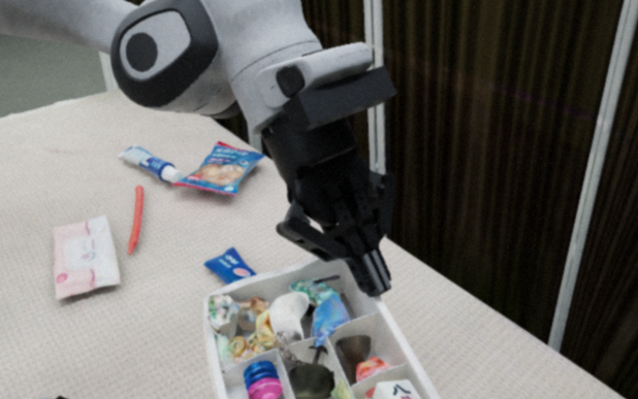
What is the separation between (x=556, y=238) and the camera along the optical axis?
125.1cm

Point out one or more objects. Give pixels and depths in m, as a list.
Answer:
- pink wet wipes pack [82, 270]: 0.841 m
- blue snack bag [212, 174]: 1.057 m

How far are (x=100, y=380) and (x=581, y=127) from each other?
93.3 cm

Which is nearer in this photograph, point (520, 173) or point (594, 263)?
point (594, 263)

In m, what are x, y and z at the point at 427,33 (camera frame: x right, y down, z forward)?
(0.223, -0.341, 1.156)

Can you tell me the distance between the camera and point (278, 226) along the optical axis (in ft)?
1.55

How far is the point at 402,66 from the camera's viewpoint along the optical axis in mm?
1243

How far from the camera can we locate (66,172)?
3.683 ft

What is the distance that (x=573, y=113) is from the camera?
107.0 cm

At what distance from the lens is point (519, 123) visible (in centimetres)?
115.1

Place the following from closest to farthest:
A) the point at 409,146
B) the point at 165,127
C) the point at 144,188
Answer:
the point at 144,188 → the point at 165,127 → the point at 409,146

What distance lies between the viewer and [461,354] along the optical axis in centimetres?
75.6

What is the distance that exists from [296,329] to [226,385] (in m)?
0.08

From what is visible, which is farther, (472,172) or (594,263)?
(472,172)

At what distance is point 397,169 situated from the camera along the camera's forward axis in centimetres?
144.5

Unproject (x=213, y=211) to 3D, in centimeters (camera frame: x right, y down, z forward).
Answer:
(-19.1, 2.2, 101.6)

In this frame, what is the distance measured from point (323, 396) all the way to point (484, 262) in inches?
42.28

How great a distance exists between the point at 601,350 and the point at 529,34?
576 millimetres
